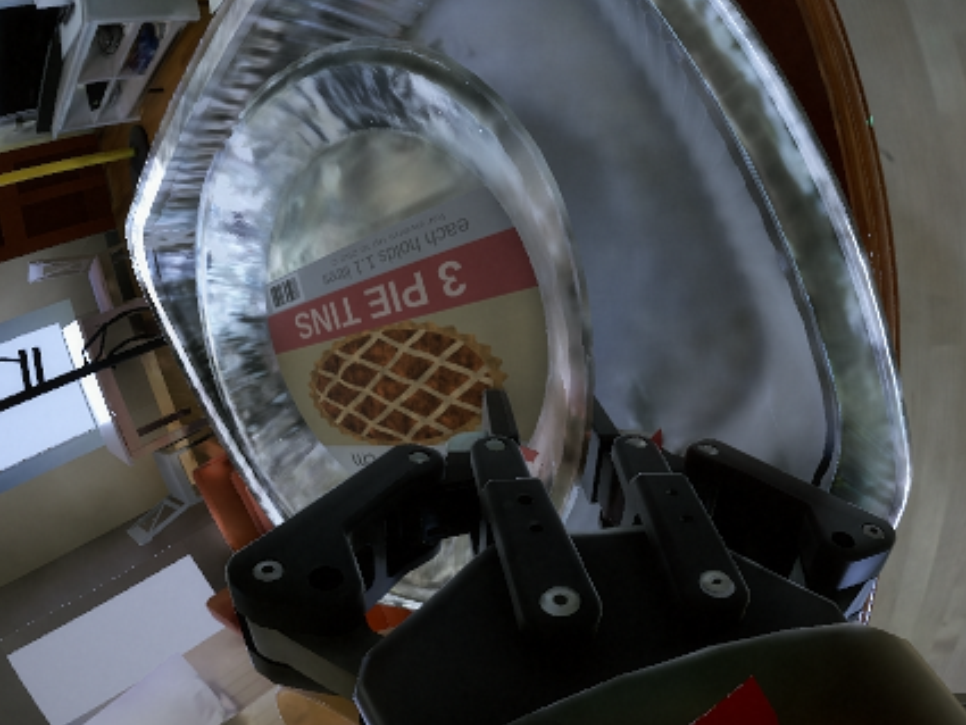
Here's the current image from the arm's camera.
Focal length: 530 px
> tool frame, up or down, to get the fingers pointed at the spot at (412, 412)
down
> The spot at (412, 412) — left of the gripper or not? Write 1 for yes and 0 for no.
1
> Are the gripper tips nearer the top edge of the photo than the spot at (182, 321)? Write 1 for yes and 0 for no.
0
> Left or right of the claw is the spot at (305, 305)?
left
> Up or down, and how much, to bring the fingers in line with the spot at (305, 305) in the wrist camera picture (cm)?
1.6 centimetres up
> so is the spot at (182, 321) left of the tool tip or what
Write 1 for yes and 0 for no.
1
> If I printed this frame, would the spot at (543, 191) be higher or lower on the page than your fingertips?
higher
